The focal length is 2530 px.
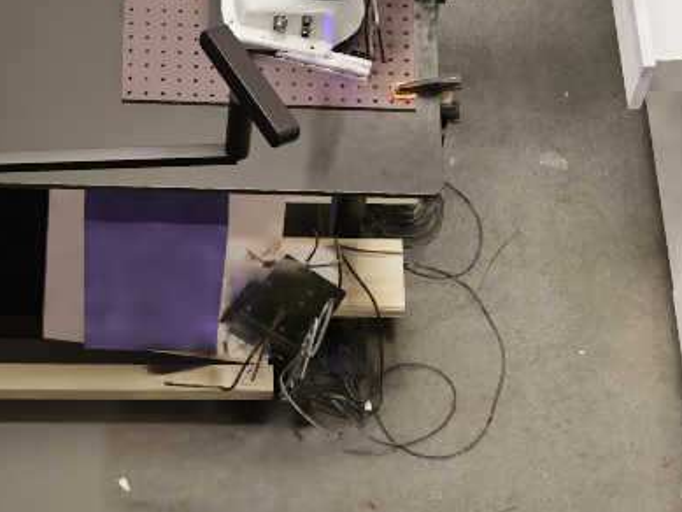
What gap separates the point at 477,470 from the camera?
14.786ft

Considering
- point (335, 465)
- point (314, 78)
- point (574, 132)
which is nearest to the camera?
point (314, 78)

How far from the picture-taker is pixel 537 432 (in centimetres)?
455.4

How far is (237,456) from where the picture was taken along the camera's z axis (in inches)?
176.30

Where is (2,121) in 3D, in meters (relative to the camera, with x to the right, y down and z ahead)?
(-0.517, -0.205, 3.866)

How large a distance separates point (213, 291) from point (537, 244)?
0.790 m

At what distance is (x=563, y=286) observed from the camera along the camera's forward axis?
4.704 metres

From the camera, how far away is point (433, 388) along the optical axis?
15.020 ft

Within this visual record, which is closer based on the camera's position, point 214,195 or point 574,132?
point 214,195

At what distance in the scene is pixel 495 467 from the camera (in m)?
4.513

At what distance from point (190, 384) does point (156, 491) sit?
20.5 cm

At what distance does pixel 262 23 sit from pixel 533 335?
101.1 cm

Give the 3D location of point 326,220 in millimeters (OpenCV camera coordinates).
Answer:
(-26, -66, 4619)

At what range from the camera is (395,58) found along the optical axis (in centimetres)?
397.2

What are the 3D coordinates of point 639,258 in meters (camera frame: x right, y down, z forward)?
(0.559, 0.005, 4.748)

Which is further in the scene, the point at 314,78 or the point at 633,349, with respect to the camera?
the point at 633,349

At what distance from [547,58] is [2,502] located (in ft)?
4.582

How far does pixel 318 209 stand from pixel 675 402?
0.753 m

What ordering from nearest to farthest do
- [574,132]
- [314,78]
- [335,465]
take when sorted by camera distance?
[314,78]
[335,465]
[574,132]

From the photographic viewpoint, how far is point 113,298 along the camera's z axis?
423.0cm

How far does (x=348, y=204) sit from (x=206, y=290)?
0.373m

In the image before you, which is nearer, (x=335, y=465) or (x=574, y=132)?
(x=335, y=465)

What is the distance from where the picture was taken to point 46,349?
454.6 cm
